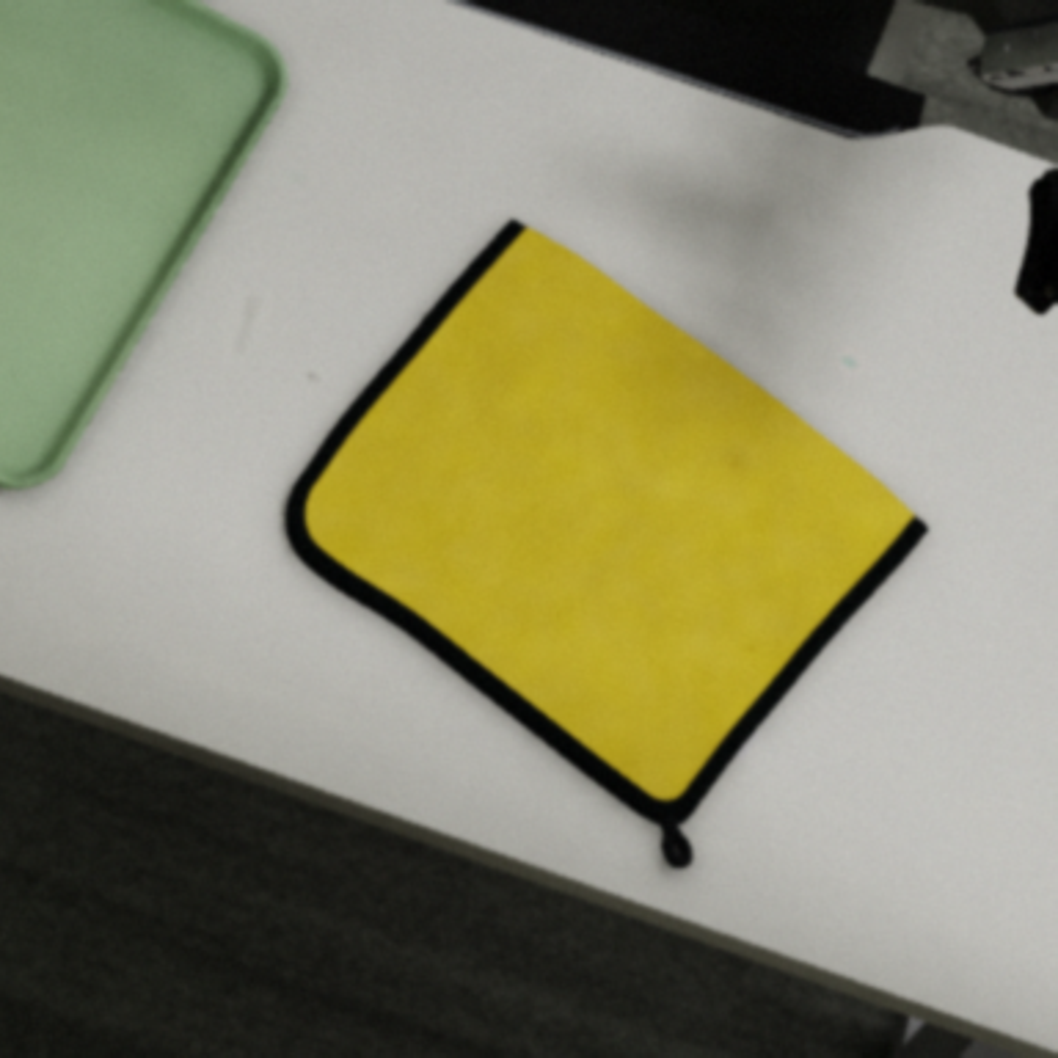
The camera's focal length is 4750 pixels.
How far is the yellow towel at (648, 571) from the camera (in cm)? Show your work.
Physical size ~ 30.6 cm
Edge pixels: (385, 361), (791, 685)
Apparent size = sqrt((791 - 385)**2 + (685 - 361)**2) = 519 px
Depth = focal length * physical size / apparent size = 4750 * 30.6 / 519 = 280.1 cm
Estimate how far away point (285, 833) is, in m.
3.499
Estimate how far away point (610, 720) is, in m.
2.730
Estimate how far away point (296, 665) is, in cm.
270.9
